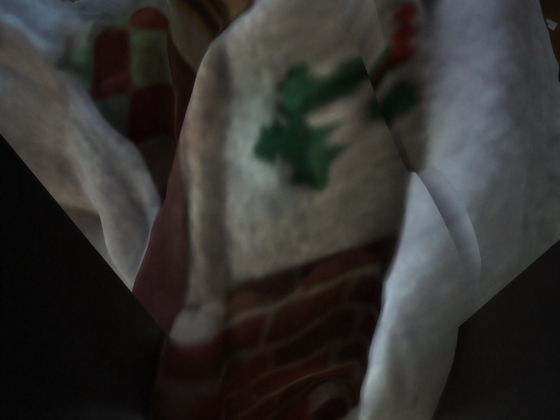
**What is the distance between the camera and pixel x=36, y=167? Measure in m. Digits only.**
0.131

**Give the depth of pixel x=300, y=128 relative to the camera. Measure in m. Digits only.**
0.085

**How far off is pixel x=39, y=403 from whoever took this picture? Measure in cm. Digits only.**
4.7

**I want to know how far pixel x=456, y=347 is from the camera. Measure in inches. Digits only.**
3.3

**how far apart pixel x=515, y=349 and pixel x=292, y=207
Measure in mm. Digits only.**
36

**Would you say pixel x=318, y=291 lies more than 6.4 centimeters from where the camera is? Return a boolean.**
true

